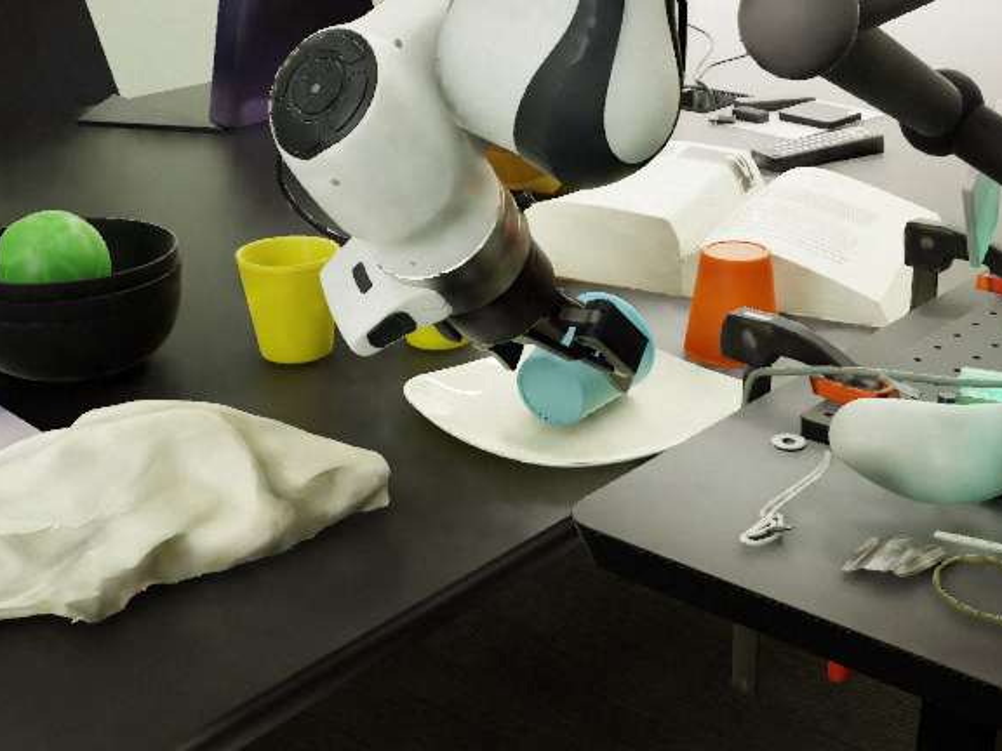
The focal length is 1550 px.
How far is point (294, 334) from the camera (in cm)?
118.2
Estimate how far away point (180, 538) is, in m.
0.881
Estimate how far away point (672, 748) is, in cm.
195.3
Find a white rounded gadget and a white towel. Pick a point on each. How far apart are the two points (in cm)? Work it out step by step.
White rounded gadget: at (940, 470), depth ≈ 70.9 cm
White towel: at (251, 498), depth ≈ 88.9 cm
Difference in the image plane ≈ 36.3 cm
Depth difference = 88.9 - 70.9 = 18.0 cm
Straight-line distance = √(difference in the image plane² + depth difference²) = √(36.3² + 18.0²) = 40.5 cm
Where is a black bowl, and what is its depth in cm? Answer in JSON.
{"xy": [94, 306], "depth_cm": 110.7}
